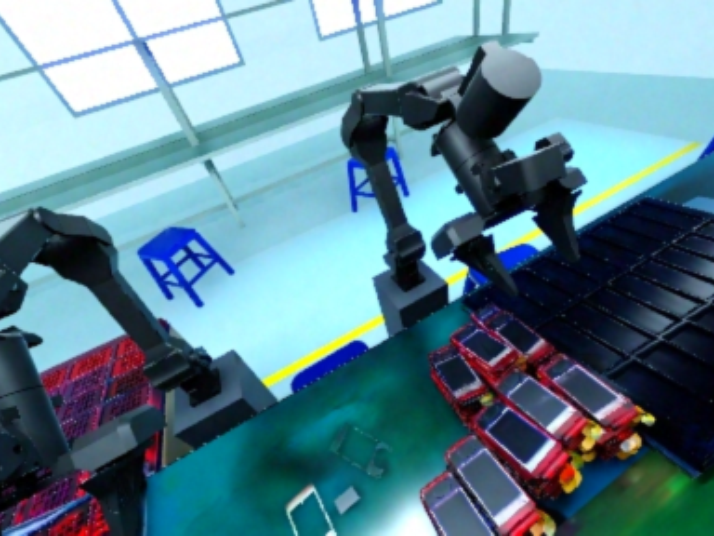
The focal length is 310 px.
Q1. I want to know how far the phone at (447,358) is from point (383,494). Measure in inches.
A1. 8.9 inches.

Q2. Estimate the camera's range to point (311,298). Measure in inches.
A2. 75.2 inches.

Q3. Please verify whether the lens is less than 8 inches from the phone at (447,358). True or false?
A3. False.

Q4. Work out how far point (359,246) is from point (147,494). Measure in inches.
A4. 69.8 inches.

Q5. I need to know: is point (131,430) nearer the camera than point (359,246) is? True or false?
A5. True.

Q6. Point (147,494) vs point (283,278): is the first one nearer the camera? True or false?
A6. True.

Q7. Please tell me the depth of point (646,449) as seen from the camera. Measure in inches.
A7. 16.5 inches.

